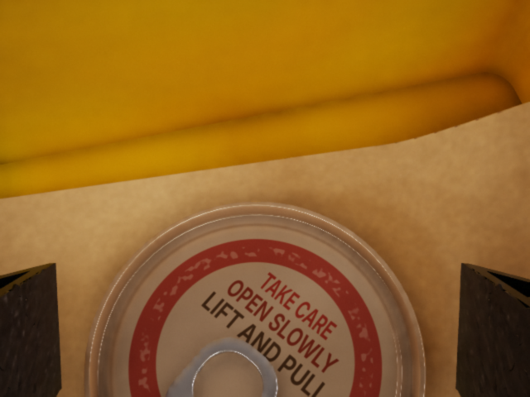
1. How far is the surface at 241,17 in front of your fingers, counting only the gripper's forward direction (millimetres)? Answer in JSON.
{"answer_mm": 25}
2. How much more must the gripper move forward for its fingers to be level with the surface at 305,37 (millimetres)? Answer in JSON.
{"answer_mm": 37}
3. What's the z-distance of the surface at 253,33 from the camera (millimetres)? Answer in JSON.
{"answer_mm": 153}
